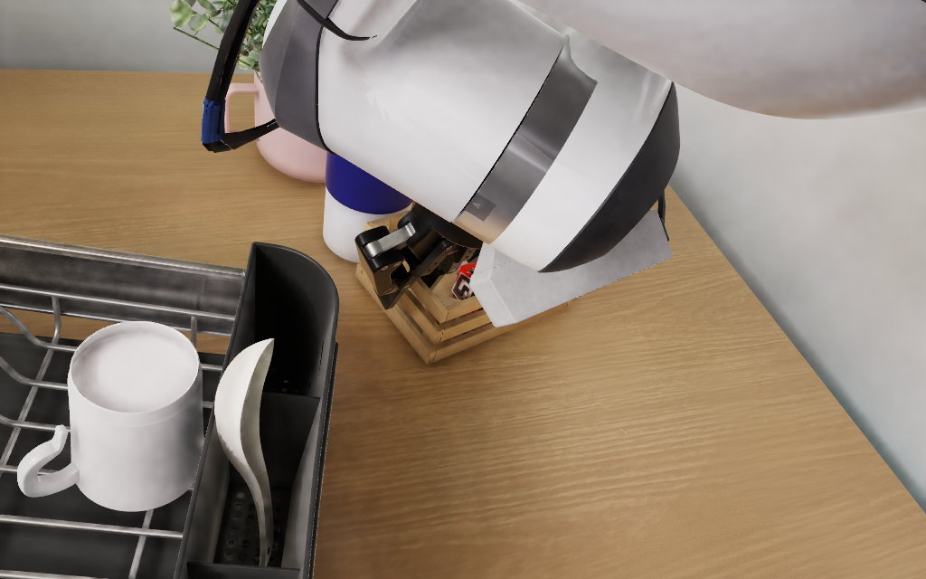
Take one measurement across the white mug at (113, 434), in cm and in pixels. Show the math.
Real size ≈ 10.2 cm
Opposite edges: (102, 505), (131, 321)
Size in pixels = sqrt((131 - 102)^2 + (505 - 321)^2) = 186 px
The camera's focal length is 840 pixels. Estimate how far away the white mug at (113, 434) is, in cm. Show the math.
Depth = focal length * real size / size in pixels = 840 * 10.2 / 186 = 46.1 cm
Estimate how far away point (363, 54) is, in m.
0.312
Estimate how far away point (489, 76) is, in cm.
32.8
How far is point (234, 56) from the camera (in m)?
0.396
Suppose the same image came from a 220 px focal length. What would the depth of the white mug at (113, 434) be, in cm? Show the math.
Depth = focal length * real size / size in pixels = 220 * 10.2 / 186 = 12.1 cm
